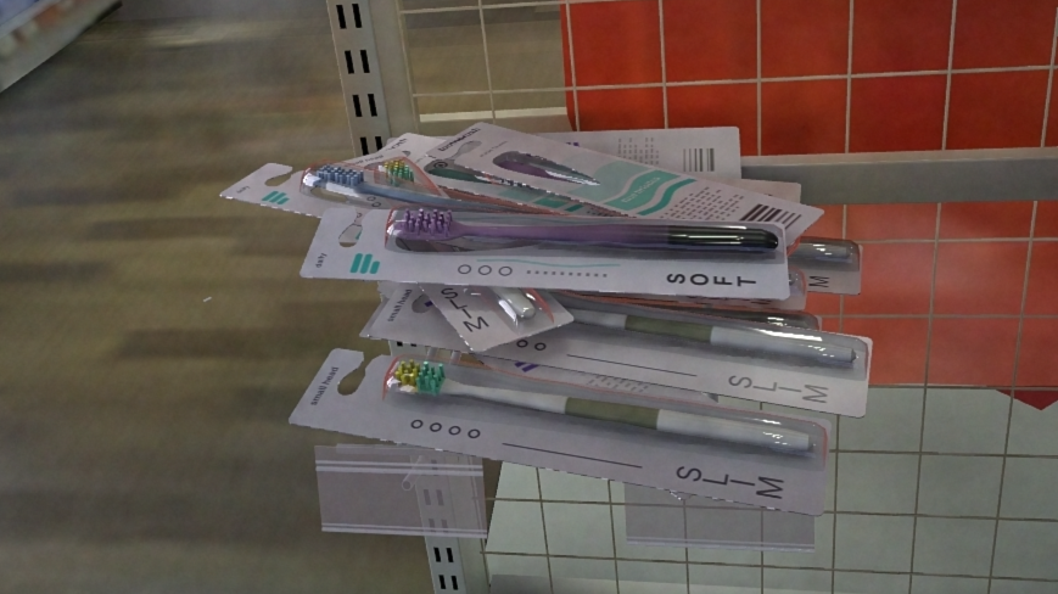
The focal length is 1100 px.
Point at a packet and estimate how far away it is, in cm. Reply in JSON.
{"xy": [783, 457], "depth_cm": 43.9}
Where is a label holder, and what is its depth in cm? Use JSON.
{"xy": [409, 483], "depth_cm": 49.8}
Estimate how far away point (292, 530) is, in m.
1.349
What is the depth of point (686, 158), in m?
0.691
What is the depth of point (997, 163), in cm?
66.3
